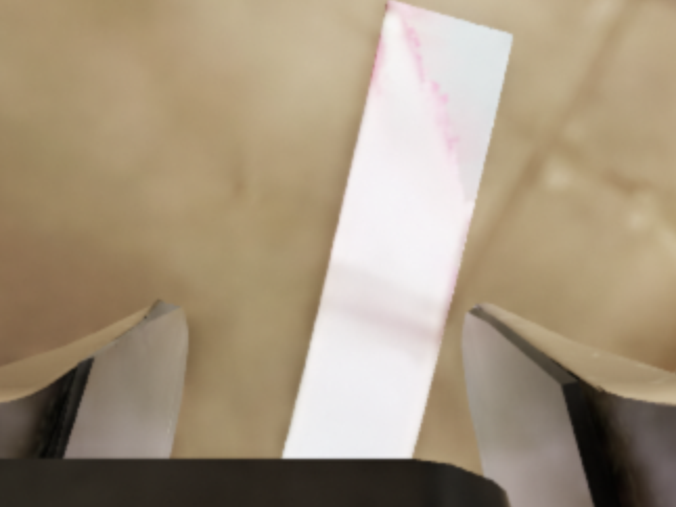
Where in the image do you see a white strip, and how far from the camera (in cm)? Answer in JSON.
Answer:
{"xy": [352, 344], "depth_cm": 19.1}

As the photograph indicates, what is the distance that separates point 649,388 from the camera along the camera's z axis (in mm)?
82

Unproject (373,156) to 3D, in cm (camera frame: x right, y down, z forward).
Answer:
(0.9, -2.5, 18.6)

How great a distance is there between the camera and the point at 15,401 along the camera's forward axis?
0.077 metres

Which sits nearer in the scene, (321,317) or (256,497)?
(256,497)

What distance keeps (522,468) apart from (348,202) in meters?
0.093

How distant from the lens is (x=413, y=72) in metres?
0.183

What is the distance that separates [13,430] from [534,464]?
6.5 cm

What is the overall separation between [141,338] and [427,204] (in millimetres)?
94

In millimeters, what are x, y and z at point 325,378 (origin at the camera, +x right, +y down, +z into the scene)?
(-3, 32, 192)

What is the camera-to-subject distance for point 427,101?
18.4 cm

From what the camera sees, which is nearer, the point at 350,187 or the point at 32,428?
the point at 32,428

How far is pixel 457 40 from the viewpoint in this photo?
0.598 ft

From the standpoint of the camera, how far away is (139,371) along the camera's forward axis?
0.372 ft

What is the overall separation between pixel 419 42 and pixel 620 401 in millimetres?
125

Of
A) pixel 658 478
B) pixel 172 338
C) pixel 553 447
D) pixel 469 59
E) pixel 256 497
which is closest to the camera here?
pixel 256 497

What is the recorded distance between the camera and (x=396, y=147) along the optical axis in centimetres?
18.5

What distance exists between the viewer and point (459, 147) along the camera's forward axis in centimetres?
18.6
